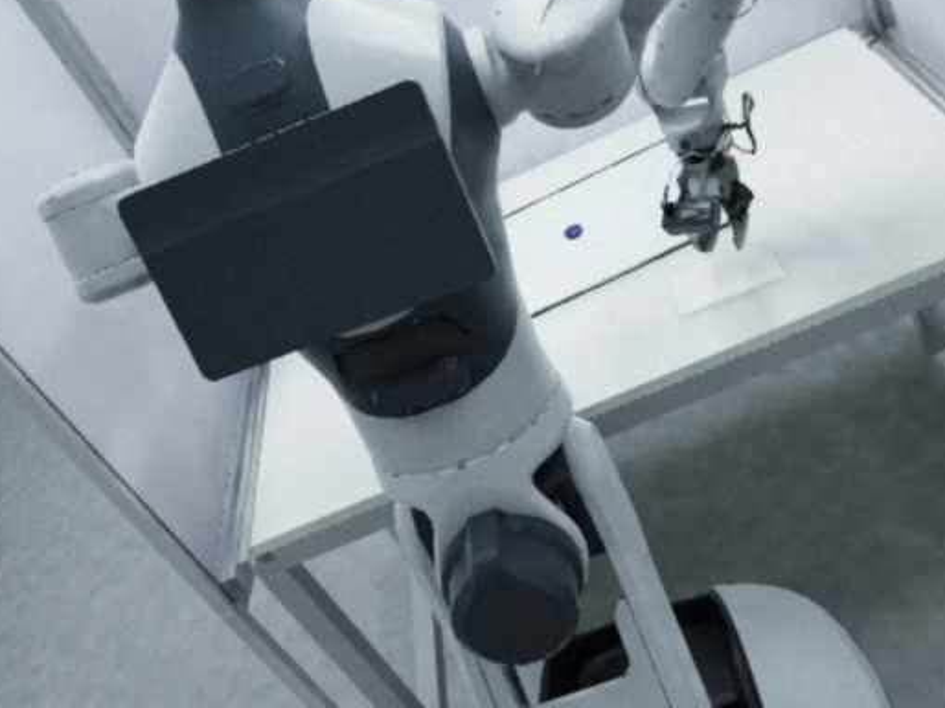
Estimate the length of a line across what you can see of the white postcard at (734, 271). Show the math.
Real size ≈ 14.0 cm
Edges: (675, 295), (774, 257)
Size in pixels = √((774 - 675)² + (295 - 257)²) = 106 px
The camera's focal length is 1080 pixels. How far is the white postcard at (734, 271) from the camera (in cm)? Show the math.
Distance = focal length × real size / size in pixels = 1080 × 14.0 / 106 = 142.6 cm
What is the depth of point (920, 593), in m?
1.81
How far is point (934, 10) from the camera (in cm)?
152.9
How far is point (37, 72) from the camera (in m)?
1.58
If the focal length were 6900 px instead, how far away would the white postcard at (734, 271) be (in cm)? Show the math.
Distance = focal length × real size / size in pixels = 6900 × 14.0 / 106 = 911.3 cm
